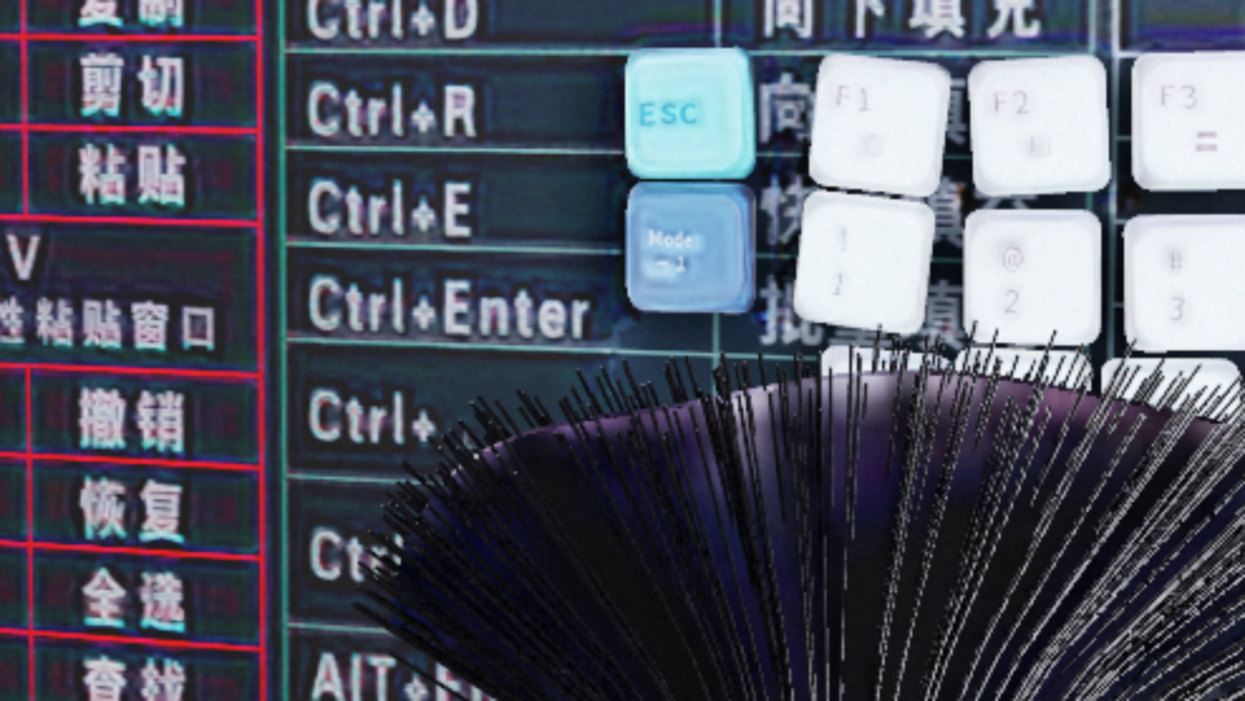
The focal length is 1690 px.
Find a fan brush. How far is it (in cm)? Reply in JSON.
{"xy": [764, 666], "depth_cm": 8.5}
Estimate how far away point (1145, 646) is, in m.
0.08
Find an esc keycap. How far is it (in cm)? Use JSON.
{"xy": [679, 99], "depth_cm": 22.1}
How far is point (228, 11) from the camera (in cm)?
24.3
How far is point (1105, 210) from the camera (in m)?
0.22
